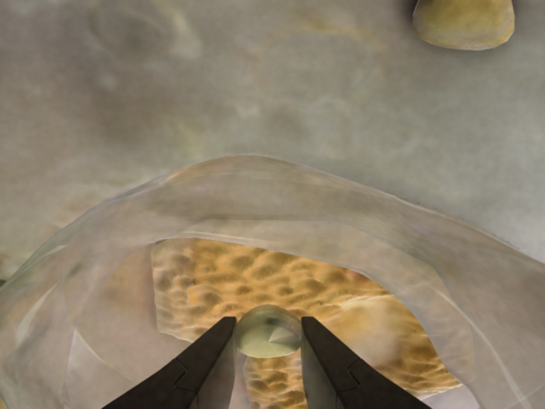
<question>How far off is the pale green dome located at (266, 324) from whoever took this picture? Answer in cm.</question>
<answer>15.5</answer>
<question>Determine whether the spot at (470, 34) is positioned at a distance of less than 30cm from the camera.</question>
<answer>Yep.</answer>
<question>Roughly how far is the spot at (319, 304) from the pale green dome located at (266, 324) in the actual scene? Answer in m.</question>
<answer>0.086</answer>
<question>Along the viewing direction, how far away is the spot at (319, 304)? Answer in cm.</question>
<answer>23.7</answer>
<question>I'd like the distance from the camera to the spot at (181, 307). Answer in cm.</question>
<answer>24.8</answer>
